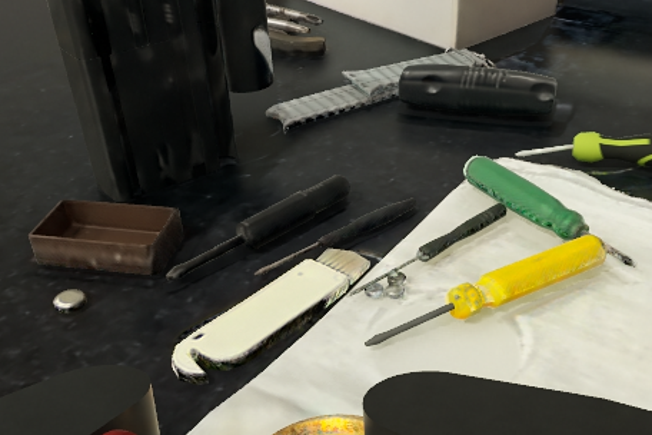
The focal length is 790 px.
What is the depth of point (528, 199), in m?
0.305
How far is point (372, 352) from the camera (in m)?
0.256
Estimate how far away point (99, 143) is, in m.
0.323
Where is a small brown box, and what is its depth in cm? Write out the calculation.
Position in the image: (137, 246)
Endpoints: (32, 230), (179, 242)
Apparent span = sqrt((179 - 32)^2 + (242 - 230)^2) = 147 px
Real span ≈ 5.5 cm
Distance = focal length * real span / apparent span = 790 * 5.5 / 147 = 29.6 cm
